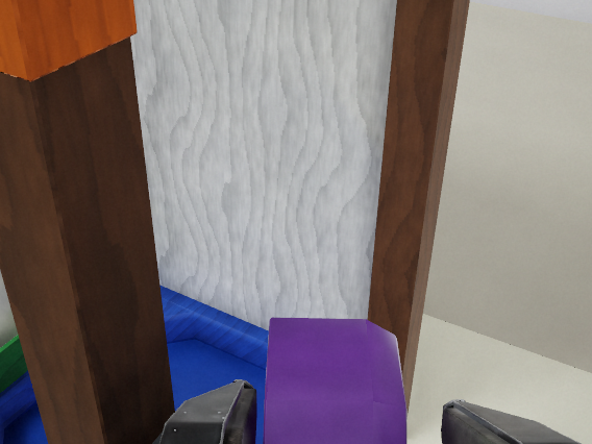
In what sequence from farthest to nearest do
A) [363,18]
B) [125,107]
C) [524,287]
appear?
[524,287] → [363,18] → [125,107]

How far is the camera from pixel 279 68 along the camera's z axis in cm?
19.7

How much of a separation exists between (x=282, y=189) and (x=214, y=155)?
0.025 meters

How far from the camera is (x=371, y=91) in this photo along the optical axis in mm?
186

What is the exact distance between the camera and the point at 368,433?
8.0 cm

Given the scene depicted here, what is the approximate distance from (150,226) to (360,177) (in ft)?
0.400

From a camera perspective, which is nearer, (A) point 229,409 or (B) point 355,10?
(A) point 229,409

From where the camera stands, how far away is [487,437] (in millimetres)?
81

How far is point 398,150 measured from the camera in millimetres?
181

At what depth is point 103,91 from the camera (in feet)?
0.235

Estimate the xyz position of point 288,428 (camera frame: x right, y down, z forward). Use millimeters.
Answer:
(-1, 22, 80)

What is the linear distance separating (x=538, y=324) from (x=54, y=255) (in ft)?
0.813

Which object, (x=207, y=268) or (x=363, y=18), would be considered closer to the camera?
(x=363, y=18)

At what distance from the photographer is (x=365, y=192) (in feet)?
0.666

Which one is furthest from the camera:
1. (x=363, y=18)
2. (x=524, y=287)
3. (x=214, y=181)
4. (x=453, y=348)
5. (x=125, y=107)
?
(x=524, y=287)

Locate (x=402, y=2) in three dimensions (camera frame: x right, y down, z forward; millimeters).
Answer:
(24, -48, 161)

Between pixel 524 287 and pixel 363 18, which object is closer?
pixel 363 18

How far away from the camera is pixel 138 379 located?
93mm

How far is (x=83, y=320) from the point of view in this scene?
8.0 centimetres

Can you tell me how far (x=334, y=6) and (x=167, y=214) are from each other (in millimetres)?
103

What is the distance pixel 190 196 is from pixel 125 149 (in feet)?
0.541

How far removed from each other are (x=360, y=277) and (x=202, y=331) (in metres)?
0.072

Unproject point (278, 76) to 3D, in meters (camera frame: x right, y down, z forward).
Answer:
(-0.005, -0.039, 0.199)
